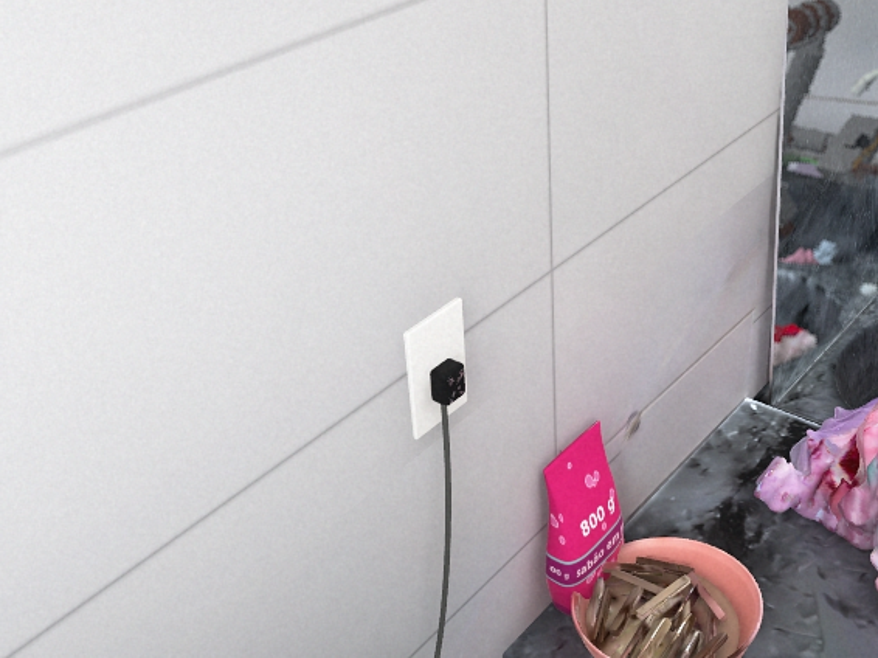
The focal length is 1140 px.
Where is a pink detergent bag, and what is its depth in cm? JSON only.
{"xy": [591, 534], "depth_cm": 129.8}
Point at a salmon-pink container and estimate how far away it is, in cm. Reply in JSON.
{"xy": [742, 601], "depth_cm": 130.2}
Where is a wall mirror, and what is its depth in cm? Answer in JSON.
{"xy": [857, 50], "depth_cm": 168.8}
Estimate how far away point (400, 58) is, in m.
0.892
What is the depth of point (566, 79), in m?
1.092
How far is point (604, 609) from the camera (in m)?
1.279
